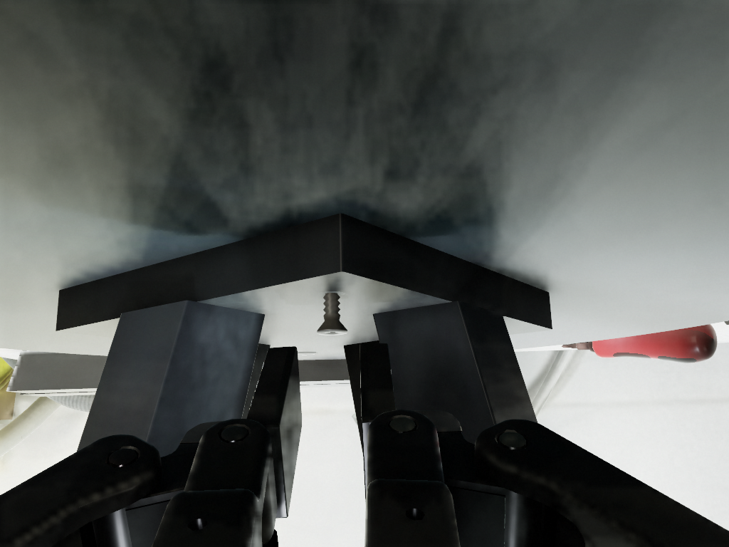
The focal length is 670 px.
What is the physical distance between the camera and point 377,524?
0.283 ft

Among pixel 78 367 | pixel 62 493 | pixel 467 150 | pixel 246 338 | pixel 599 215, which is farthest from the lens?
pixel 78 367

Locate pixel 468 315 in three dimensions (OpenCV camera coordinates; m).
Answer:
(0.030, 0.012, 0.191)

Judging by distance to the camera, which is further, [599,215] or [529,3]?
[599,215]

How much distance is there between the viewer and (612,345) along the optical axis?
440 mm

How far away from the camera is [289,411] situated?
14.3 centimetres

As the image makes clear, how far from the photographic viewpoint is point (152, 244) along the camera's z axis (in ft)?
0.58

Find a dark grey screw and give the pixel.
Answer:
[332,318]

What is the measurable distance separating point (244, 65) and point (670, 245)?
0.470 ft

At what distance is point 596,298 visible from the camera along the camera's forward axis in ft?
0.87

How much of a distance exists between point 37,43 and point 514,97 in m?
0.07

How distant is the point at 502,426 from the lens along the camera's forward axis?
0.381 feet

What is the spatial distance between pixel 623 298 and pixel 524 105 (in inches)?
7.15

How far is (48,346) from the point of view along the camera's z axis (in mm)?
359

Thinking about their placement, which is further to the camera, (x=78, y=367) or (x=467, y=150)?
(x=78, y=367)

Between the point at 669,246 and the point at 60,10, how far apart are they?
0.17 m

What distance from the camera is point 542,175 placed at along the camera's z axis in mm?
136

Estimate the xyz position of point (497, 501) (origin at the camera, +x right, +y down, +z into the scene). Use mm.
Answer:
(22, 37, 110)
